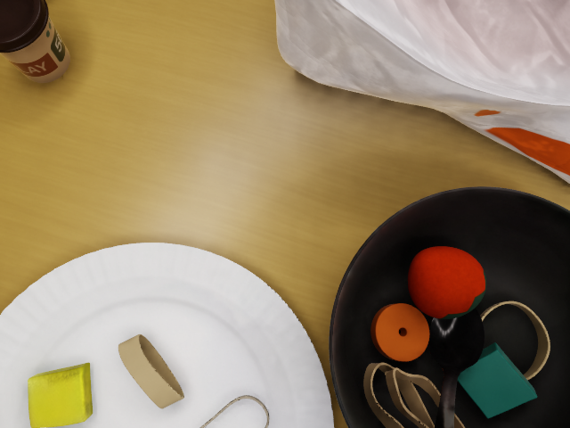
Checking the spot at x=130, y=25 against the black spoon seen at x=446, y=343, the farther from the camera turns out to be the spot at x=130, y=25.
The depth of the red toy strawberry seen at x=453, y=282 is 0.255 metres.
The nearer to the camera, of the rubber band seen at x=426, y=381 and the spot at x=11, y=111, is the rubber band seen at x=426, y=381.
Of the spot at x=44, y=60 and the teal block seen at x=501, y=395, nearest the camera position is the teal block seen at x=501, y=395.
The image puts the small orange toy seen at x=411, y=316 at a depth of 0.285 metres.
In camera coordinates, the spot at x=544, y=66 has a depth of 0.315 metres.
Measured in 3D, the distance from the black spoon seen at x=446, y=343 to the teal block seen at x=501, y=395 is 0.040 metres.
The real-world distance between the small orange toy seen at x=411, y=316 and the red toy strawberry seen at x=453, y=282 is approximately 0.042 metres.
